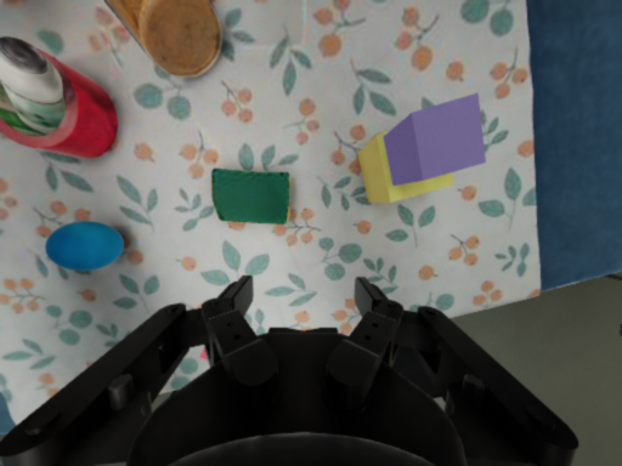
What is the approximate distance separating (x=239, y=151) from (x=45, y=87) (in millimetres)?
170

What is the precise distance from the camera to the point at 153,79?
231 millimetres

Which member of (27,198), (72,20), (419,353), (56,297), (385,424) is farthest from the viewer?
(56,297)

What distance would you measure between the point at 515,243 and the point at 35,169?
69.3 cm

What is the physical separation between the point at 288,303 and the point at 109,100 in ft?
1.180

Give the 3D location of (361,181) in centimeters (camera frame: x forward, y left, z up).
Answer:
(25.9, -7.2, 7.3)

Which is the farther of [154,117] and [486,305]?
[486,305]

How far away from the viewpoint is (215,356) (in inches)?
3.03

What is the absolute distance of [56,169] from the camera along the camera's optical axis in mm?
244

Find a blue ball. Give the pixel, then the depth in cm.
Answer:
(74, 246), 20.7 cm

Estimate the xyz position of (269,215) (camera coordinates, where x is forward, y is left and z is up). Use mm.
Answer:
(234, 54, 23)

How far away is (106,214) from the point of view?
0.843 ft

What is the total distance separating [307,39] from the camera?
0.228 metres

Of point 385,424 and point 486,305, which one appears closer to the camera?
point 385,424

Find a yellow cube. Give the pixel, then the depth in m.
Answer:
(377, 151), 0.192 m

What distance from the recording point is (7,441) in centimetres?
4.1

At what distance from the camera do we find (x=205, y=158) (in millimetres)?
248

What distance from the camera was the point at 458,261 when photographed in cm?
28.3

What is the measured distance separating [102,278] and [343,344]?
387mm

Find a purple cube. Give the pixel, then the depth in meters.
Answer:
(445, 146), 0.138 meters
